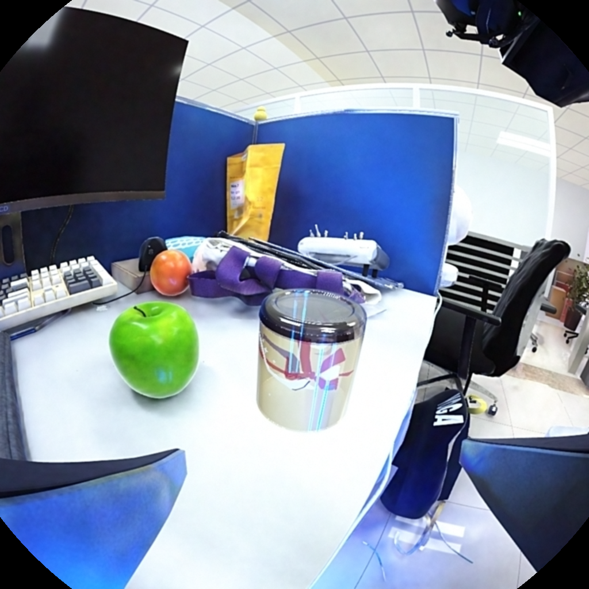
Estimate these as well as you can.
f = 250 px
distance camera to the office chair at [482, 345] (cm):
88
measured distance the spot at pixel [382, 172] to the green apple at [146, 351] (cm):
59
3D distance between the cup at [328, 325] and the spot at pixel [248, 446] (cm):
10
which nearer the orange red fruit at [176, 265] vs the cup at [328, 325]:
cup
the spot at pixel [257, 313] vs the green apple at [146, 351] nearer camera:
green apple at [146, 351]
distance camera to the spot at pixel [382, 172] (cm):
53
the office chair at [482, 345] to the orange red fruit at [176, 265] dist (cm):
116
